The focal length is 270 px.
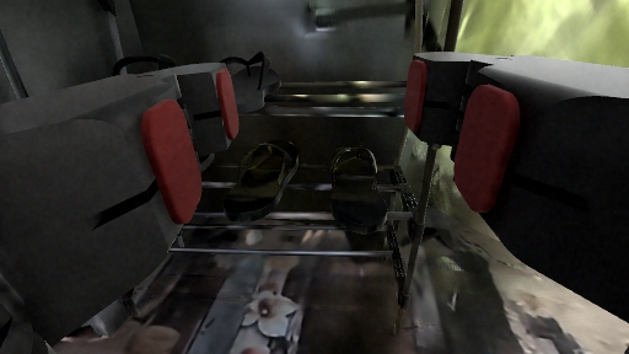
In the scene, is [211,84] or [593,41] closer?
[211,84]

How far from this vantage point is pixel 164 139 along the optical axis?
7.0 cm

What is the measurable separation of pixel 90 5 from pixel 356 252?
706mm

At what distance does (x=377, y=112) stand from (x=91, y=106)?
0.324 m

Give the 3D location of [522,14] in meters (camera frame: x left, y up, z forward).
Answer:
(-0.370, 0.290, 0.478)

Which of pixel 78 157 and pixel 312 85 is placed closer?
pixel 78 157

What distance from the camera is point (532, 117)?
5.8 cm

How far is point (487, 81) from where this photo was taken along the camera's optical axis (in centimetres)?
7.8

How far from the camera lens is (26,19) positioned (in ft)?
1.292

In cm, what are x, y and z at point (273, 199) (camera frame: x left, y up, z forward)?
(6.6, -3.6, 43.0)

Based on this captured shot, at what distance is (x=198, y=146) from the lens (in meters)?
0.130

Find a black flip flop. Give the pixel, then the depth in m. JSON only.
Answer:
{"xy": [351, 213], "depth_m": 0.397}

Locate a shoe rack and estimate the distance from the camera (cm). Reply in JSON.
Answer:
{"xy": [418, 215], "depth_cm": 40.5}

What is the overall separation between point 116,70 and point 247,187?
0.281 metres

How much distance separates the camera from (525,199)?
6.2 centimetres

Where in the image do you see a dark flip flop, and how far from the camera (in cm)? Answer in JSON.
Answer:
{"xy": [272, 156], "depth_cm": 58.2}

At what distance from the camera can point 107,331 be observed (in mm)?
541

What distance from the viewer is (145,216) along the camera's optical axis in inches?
2.54

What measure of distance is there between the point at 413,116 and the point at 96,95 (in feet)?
0.421
